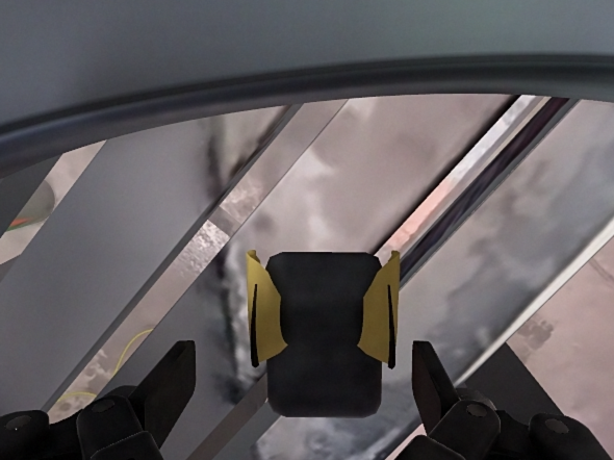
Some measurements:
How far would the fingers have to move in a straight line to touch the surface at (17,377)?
14.0 cm.
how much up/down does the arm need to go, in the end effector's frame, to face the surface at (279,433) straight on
Down by 4.9 cm.
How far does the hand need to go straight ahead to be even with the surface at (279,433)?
1.1 cm.
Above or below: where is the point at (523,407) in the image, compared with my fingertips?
Below.
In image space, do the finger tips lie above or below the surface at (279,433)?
Above.
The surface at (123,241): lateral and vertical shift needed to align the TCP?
Left by 8.2 cm / up by 4.5 cm.
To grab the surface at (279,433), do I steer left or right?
Left.
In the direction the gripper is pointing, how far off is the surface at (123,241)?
0.6 cm.
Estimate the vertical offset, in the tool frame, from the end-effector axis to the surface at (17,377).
Down by 2.1 cm.
